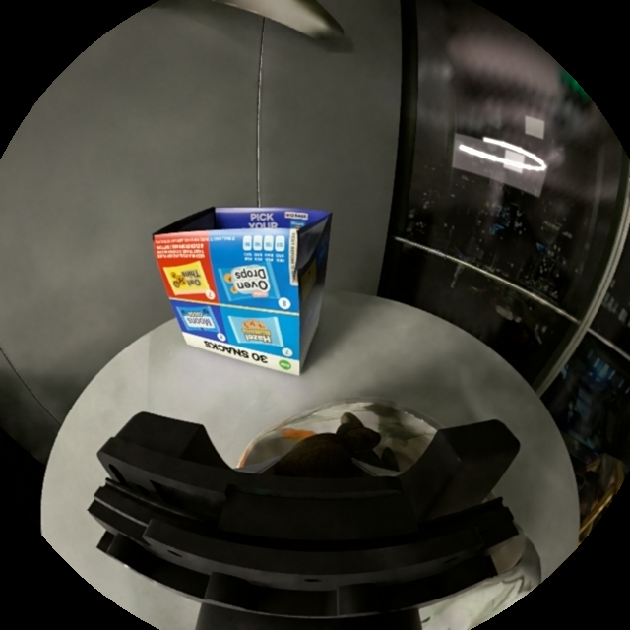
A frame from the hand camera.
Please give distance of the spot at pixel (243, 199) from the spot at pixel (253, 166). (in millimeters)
Around 118 mm.
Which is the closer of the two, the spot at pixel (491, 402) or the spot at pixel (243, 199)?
The spot at pixel (491, 402) is closer to the camera.
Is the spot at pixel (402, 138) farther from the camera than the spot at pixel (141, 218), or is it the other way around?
The more distant is the spot at pixel (402, 138).
